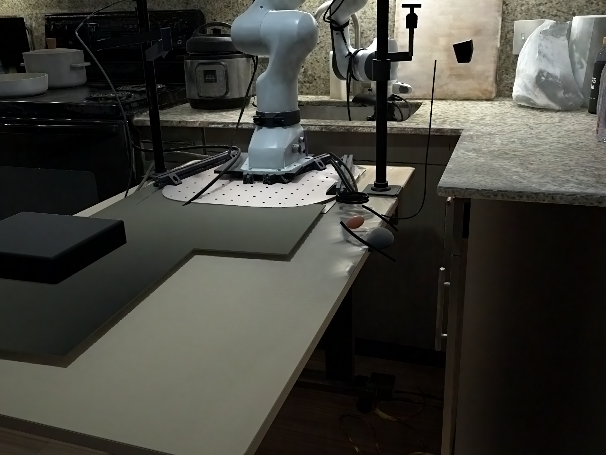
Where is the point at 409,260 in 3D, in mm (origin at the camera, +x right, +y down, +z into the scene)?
(337, 106, 1877)

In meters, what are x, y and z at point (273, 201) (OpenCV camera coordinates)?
(-0.067, -0.060, 1.352)

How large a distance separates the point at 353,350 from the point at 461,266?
631mm

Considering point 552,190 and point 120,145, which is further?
point 120,145

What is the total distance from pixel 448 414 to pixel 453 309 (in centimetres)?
27.0

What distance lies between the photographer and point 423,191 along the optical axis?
5.854 ft

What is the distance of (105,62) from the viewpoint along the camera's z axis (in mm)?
2580

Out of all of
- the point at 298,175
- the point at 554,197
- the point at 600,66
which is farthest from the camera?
the point at 600,66

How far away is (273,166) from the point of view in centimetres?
150.4

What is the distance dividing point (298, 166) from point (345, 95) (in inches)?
33.09

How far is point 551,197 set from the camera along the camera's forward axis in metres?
1.086

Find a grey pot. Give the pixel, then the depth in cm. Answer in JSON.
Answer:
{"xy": [57, 68], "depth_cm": 235.4}

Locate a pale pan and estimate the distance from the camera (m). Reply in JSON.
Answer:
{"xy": [19, 85], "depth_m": 2.135}

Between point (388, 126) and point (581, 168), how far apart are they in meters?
0.621

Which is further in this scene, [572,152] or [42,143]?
[42,143]

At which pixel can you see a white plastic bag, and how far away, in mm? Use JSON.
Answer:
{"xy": [552, 76], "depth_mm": 1849}

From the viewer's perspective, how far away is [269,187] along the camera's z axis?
4.788 feet

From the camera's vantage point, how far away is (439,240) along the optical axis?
1.818m

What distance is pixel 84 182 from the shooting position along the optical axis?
6.842ft

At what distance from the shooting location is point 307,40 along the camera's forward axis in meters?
1.441
